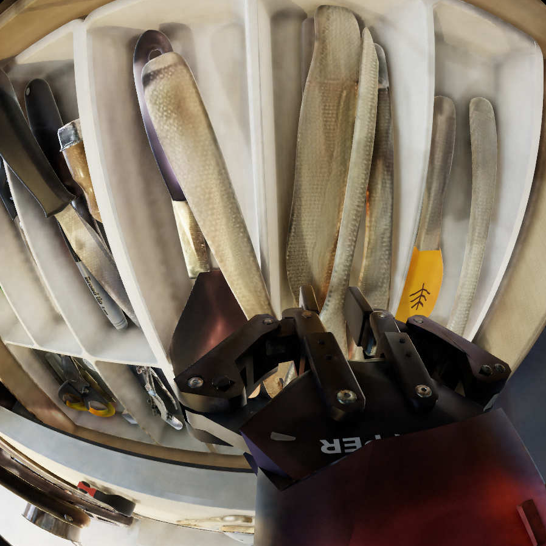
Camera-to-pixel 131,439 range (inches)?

13.6 inches

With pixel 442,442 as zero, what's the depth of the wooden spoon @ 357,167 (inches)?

4.3 inches

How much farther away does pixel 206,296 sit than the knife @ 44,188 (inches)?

3.1 inches

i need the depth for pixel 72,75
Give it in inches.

5.0 inches

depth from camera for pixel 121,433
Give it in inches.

13.8 inches

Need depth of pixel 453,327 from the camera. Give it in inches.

7.3 inches

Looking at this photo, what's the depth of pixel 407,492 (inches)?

1.1 inches

